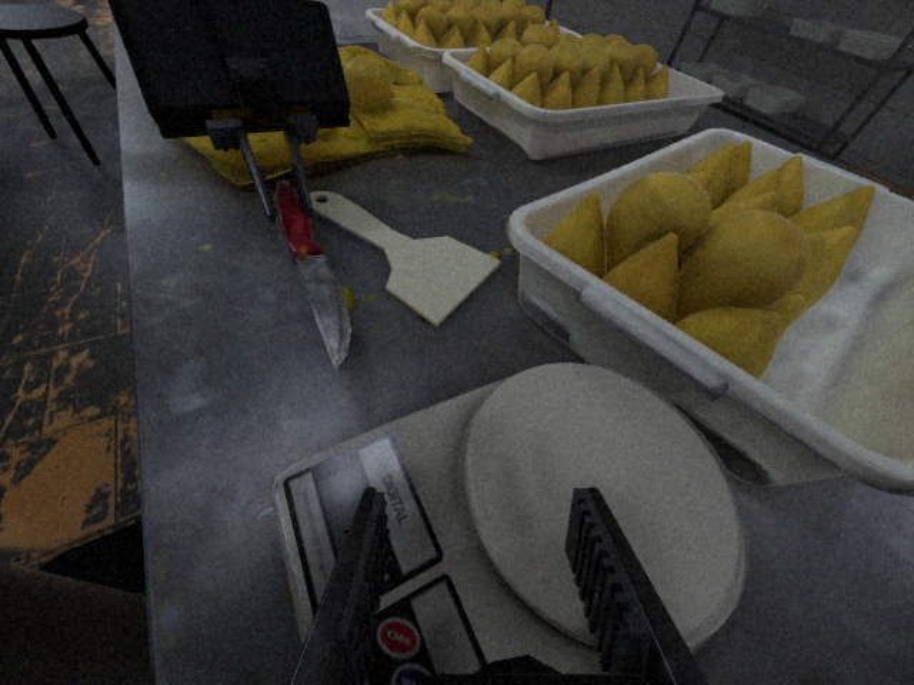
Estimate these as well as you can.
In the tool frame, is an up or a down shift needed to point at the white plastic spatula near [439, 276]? up
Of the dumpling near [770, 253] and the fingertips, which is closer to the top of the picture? the dumpling near [770, 253]
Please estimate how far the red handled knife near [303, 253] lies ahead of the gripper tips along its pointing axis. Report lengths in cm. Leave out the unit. 19.6
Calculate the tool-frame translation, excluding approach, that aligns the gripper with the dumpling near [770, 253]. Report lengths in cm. 16.7 right, then 5.9 up
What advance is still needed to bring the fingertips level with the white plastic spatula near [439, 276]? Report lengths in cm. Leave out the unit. 25.5
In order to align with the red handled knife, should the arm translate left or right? left
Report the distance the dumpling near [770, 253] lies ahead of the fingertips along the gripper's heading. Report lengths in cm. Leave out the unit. 12.8
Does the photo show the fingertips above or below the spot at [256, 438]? below
